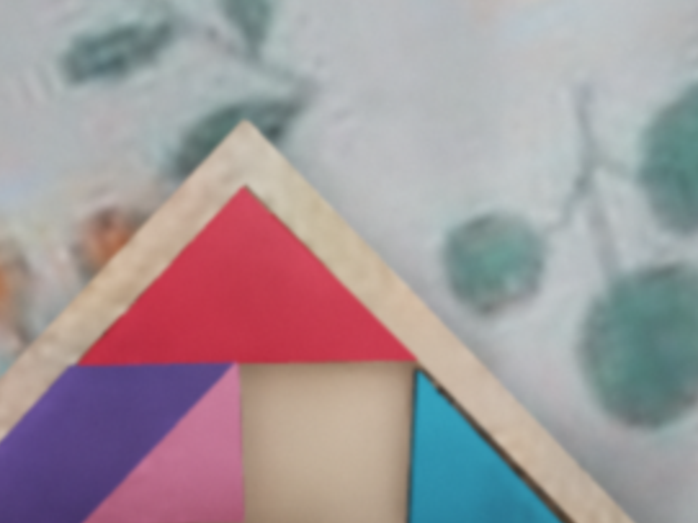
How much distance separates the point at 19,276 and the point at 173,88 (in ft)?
0.17

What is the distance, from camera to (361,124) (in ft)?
0.46

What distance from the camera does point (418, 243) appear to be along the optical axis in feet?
0.46

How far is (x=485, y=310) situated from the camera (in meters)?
0.14

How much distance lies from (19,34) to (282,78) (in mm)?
54

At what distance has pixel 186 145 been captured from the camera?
13.5 centimetres

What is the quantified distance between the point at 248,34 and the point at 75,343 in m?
0.07

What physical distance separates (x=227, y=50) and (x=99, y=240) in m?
0.05

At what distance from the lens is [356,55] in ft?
0.46

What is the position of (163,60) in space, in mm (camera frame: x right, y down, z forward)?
(-38, -39, 135)

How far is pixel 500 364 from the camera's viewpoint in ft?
0.46

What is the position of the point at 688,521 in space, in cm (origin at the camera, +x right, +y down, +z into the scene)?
(7.6, 5.9, 14.4)

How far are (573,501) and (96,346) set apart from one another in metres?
0.10

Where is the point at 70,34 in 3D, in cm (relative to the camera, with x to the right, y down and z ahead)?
(-5.7, -4.4, 13.3)

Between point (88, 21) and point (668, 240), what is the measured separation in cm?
12.7

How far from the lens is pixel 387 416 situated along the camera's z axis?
134 millimetres

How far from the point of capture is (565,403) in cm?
14.2

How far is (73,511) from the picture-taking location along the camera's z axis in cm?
12.1
